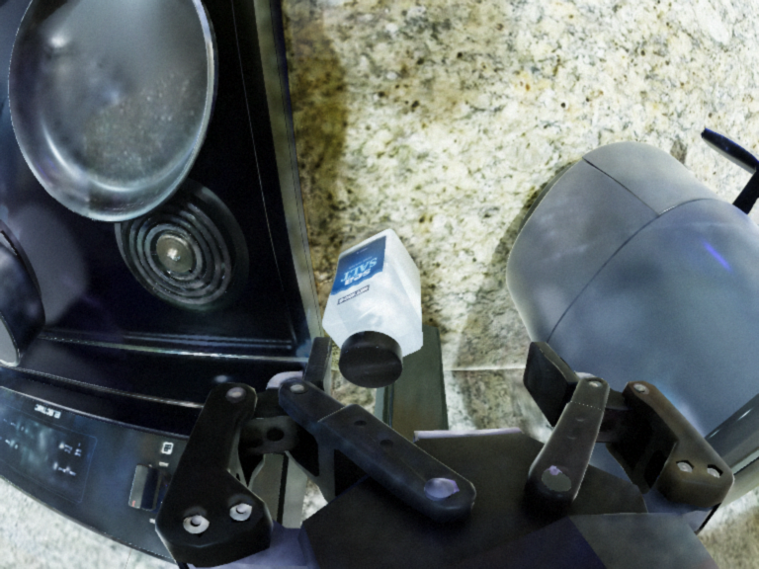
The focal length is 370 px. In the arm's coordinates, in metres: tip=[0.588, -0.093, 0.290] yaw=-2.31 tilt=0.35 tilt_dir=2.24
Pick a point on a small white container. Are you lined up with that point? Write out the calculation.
Small white container: at (370, 289)
Where the gripper would land: (413, 170)
Offset right in the picture ≈ -0.035 m
Offset up in the picture ≈ -0.078 m
Picture right, in the arm's axes = (cos(yaw), sin(yaw)) = (cos(-2.31), sin(-2.31)) = (-0.674, -0.739)
Picture up, in the arm's axes = (-sin(yaw), cos(yaw)) = (0.739, -0.674)
Move = offset right × picture right + offset up × picture up = -0.035 × (-0.674, -0.739) + (-0.078) × (0.739, -0.674) = (-0.034, 0.078) m
Goal = tip + move = (0.588, -0.093) + (-0.034, 0.078) = (0.554, -0.015) m
Length of the move = √((-0.034)² + 0.078²) = 0.085 m
Lined up (within 0.02 m)? 0.085 ≥ 0.02, so no
